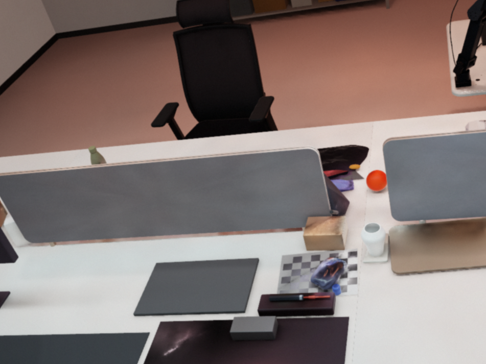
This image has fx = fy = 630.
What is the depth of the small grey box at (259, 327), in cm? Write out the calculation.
Actual span ≈ 13.6 cm
Opposite edges: (231, 328), (277, 327)
Apparent span = √((277 - 231)² + (328 - 327)²) = 46 px
Distance from the camera = focal length × actual span / apparent span = 630 × 13.6 / 46 = 186.3 cm
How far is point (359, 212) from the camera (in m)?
2.244
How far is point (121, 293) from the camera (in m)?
2.146
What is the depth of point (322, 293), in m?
1.911
